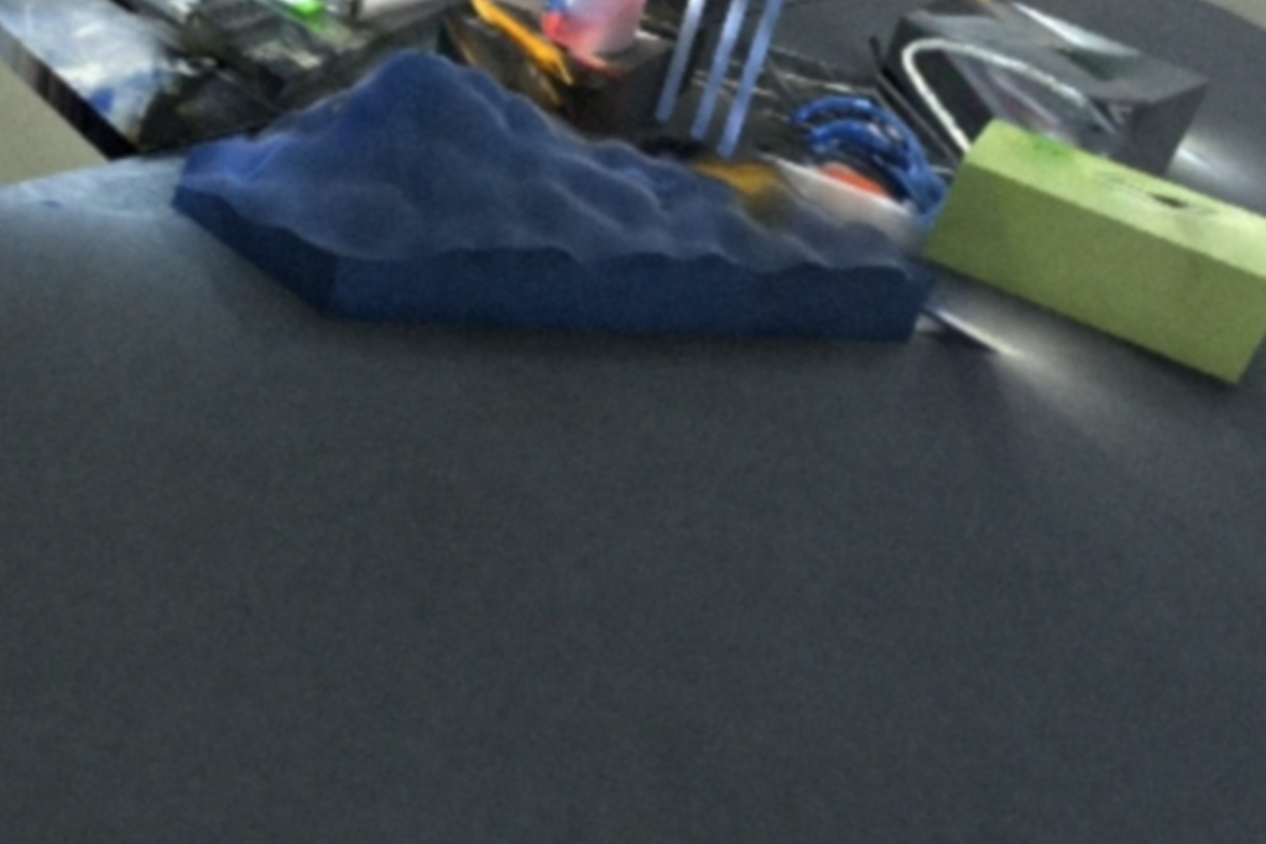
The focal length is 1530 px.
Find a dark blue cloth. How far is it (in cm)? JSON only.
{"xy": [634, 225], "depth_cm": 68.6}
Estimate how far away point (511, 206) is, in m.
0.67
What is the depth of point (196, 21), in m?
0.82
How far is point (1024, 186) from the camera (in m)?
0.76
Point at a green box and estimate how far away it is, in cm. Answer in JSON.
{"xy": [1170, 297], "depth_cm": 75.5}
